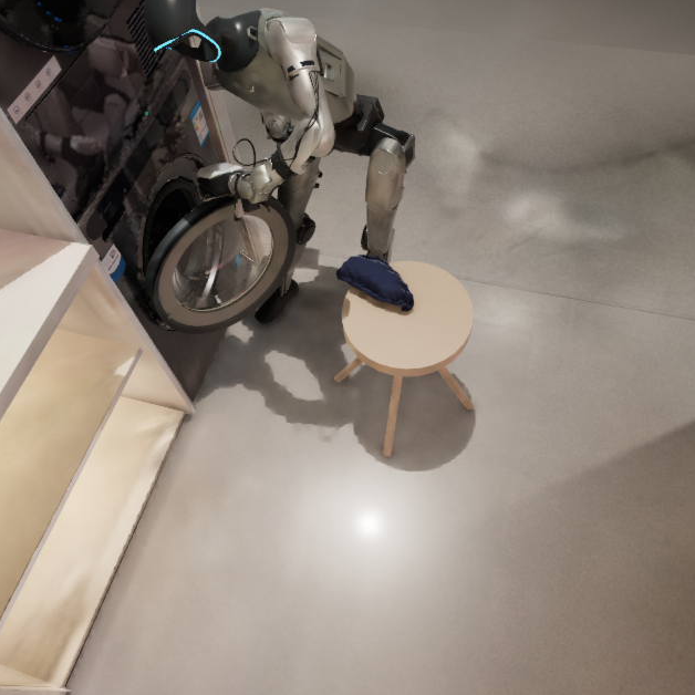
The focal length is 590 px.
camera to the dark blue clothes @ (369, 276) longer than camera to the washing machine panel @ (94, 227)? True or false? true
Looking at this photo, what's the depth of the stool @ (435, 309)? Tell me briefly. About 154 cm.
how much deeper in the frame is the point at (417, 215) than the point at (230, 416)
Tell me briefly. Something like 42 cm.
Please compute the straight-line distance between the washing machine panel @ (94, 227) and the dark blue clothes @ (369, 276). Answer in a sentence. They're about 66 cm apart.
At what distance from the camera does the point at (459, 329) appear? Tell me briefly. 150 cm.
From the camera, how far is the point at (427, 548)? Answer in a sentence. I'd say 166 cm.
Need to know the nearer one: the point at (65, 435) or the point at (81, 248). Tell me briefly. Going with the point at (81, 248).
